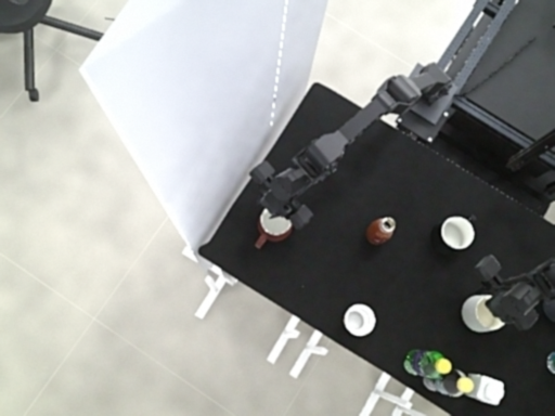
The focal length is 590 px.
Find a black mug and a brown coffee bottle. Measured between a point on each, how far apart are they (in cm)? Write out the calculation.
Black mug: pixel (461, 236), depth: about 161.2 cm
Brown coffee bottle: pixel (385, 230), depth: about 146.4 cm
Offset across the image: about 23.6 cm
Depth offset = 161.2 - 146.4 = 14.8 cm
Distance = sqrt(offset across the image^2 + depth offset^2) = sqrt(23.6^2 + 14.8^2) = 27.9 cm
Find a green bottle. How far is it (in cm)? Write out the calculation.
Position in the image: (423, 361)
Opposite edges: (426, 376), (428, 351)
Size in the image = sqrt((428 - 426)^2 + (376 - 351)^2) = 25 px
Actual size: about 5.8 cm
Distance from the camera = focal length * actual size / size in the image = 590 * 5.8 / 25 = 136.9 cm
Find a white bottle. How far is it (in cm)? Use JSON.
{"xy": [492, 393], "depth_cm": 141.3}
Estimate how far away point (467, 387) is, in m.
1.30
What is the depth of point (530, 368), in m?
1.55
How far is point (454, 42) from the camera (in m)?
1.80
